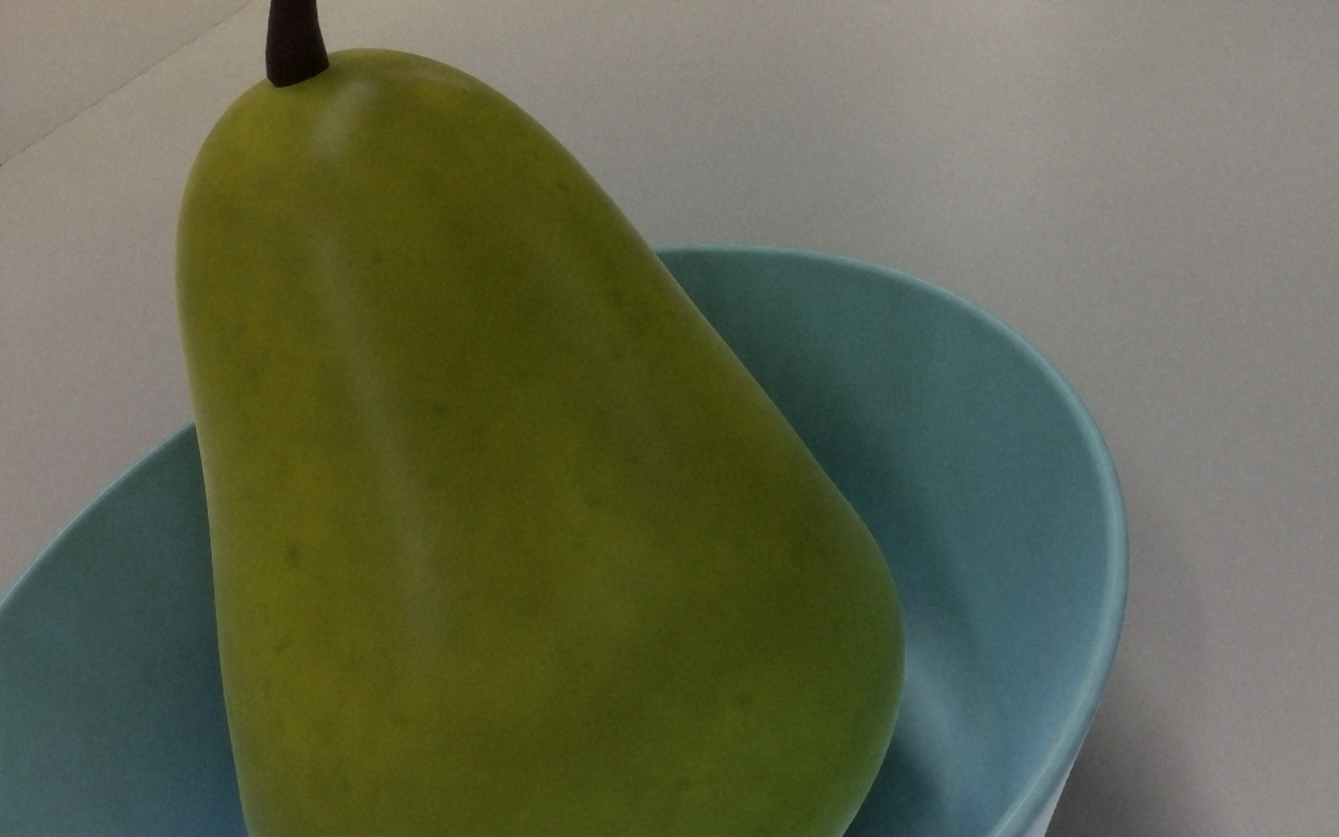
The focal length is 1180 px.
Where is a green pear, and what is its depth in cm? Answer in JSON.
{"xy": [424, 602], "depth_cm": 9.1}
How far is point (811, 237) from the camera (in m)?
0.257
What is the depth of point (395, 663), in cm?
9.1
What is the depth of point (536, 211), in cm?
10.0
